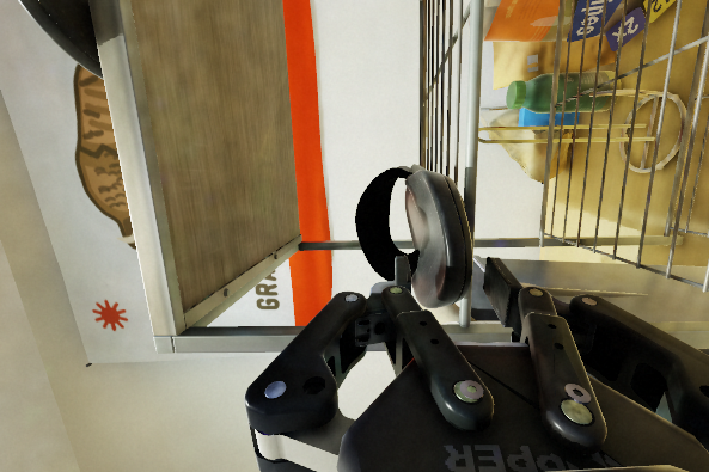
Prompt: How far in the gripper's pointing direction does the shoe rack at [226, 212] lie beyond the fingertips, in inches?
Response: Looks like 4.0in.

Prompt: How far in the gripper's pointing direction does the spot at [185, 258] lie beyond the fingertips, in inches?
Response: Looks like 1.4in.

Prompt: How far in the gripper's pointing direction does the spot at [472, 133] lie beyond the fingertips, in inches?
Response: Looks like 1.3in.

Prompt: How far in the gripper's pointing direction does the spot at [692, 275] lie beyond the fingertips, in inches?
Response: Looks like 6.9in.

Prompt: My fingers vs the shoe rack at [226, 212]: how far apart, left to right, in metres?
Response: My estimate is 0.182m left.

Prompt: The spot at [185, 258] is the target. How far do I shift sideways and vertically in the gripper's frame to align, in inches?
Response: It's 7.1in left and 0.5in down.

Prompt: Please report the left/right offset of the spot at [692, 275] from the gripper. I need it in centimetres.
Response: It's 33.4cm right.

